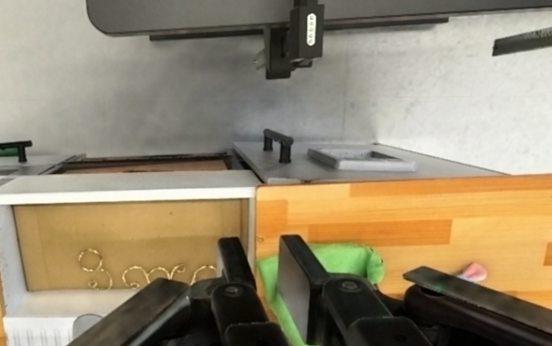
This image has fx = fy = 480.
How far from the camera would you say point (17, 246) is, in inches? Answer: It's 23.7 in away.
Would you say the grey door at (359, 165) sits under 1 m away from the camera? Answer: yes
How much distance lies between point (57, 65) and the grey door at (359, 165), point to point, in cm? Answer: Approximately 72.3 cm.
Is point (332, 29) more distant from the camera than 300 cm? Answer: no
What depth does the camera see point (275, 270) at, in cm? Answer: Approximately 58.0 cm.
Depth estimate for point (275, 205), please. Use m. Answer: It's about 0.573 m away.
